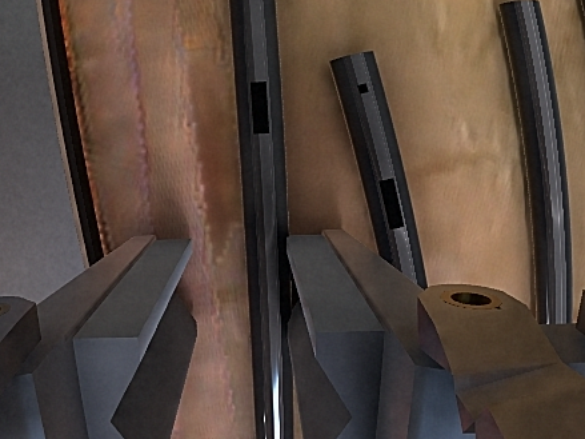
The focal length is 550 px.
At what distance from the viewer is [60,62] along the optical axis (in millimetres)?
105

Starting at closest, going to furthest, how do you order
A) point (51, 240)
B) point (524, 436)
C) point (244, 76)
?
point (524, 436) < point (244, 76) < point (51, 240)

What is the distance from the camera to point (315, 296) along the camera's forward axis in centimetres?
7.0

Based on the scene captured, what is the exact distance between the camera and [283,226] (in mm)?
108

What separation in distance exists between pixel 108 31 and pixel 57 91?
0.016m

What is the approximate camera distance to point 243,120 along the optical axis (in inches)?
4.11

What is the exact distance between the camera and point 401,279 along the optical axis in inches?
2.95

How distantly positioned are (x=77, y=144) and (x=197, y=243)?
0.109 ft

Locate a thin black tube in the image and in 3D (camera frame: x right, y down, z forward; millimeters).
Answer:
(265, 48), at (-4, -33, 101)

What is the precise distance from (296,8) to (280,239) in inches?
1.87

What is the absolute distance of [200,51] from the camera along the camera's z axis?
0.353 feet

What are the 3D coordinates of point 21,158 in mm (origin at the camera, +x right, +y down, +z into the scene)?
(-169, -45, 318)

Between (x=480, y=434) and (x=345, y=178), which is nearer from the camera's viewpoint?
(x=480, y=434)

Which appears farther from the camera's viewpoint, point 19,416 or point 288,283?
point 288,283

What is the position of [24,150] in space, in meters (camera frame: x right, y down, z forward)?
(-0.167, -0.050, 0.317)

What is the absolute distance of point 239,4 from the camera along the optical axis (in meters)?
0.100

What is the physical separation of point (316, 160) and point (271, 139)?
1.3 cm

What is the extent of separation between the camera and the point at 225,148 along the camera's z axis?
111mm
